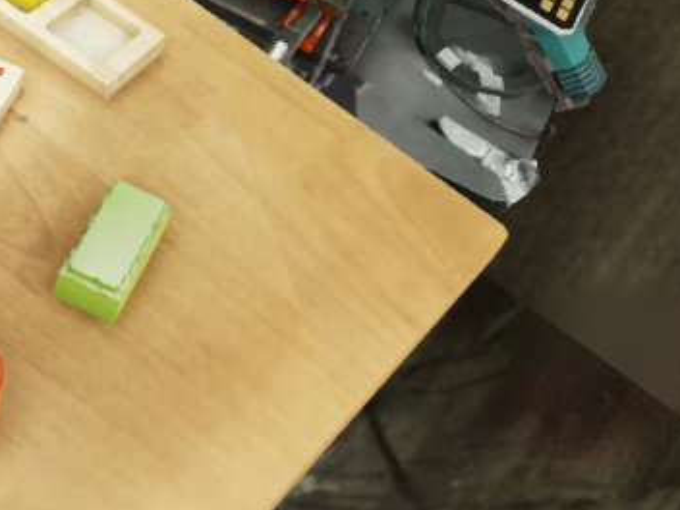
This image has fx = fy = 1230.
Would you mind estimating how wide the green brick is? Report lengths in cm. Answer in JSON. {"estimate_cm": 3.5}
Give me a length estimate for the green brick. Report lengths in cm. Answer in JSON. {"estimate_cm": 6.5}
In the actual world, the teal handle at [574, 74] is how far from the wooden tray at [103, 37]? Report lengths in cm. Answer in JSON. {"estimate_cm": 40.0}
